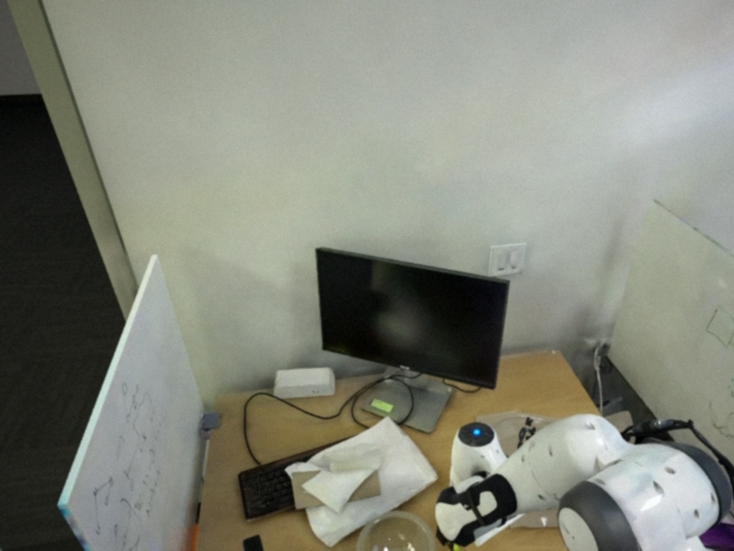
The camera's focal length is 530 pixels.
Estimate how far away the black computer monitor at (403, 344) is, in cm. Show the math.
True size: about 52.9 cm
Opposite edges: (321, 330), (499, 362)
Size in pixels = sqrt((499 - 321)^2 + (362 - 330)^2) = 181 px
Distance = focal length * true size / size in pixels = 530 * 52.9 / 181 = 154.9 cm
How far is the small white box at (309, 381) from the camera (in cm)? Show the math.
True size: about 18.3 cm
Opposite edges: (274, 384), (334, 380)
Size in pixels = sqrt((334 - 274)^2 + (384 - 380)^2) = 60 px
Distance = focal length * true size / size in pixels = 530 * 18.3 / 60 = 161.7 cm
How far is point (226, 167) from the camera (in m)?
1.371
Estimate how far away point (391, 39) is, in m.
1.280
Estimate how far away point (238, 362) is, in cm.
172.3
